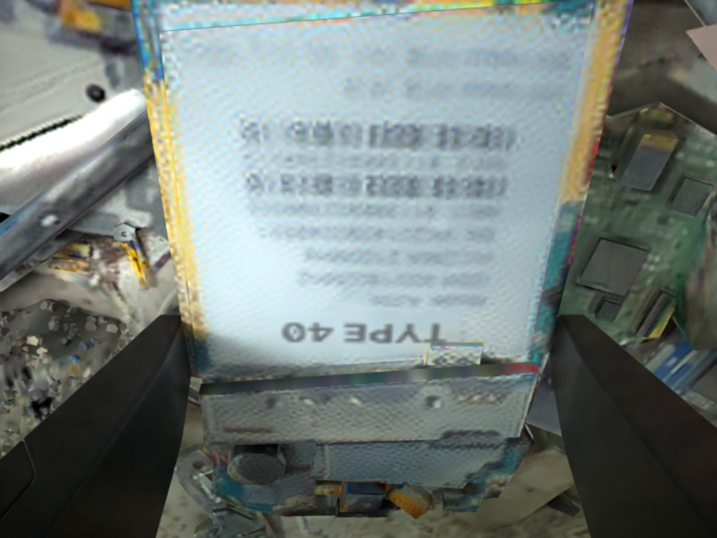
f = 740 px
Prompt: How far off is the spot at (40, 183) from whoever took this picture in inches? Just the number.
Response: 5.1

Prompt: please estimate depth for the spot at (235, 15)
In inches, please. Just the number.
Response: 3.5

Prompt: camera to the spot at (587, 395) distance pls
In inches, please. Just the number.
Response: 4.2

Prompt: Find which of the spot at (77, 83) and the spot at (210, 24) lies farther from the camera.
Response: spot at (77, 83)

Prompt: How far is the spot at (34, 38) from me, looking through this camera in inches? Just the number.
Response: 4.4

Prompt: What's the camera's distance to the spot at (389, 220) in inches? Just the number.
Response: 4.2

